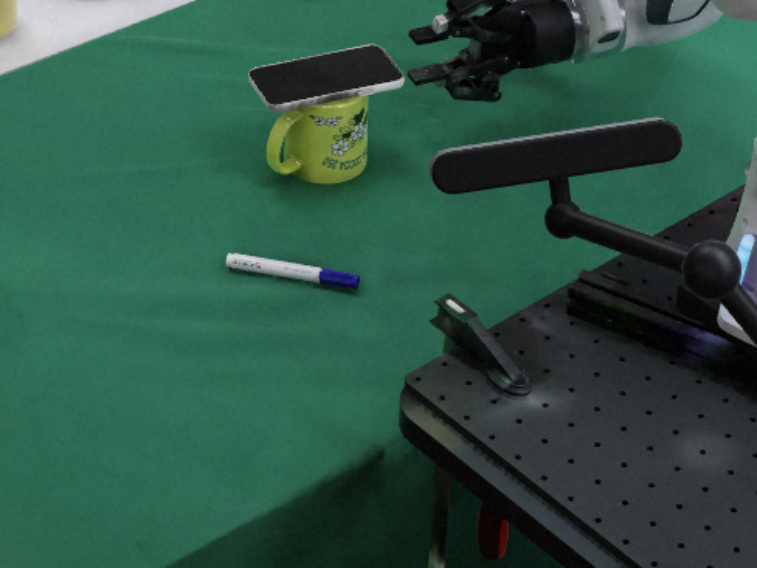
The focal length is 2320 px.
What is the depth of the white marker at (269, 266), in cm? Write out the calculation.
Physical size ~ 9.1 cm
Edge pixels: (226, 259), (317, 275)
Size in the image = sqrt((317 - 226)**2 + (275 - 259)**2) = 92 px
Depth = focal length * physical size / size in the image = 2320 * 9.1 / 92 = 229.5 cm
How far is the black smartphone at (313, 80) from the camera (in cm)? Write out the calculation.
Physical size ~ 14.9 cm
Edge pixels: (256, 92), (395, 64)
Size in the image = sqrt((395 - 256)**2 + (92 - 64)**2) = 142 px
Depth = focal length * physical size / size in the image = 2320 * 14.9 / 142 = 243.4 cm
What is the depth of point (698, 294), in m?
1.52
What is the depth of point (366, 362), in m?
2.15
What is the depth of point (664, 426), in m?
1.89
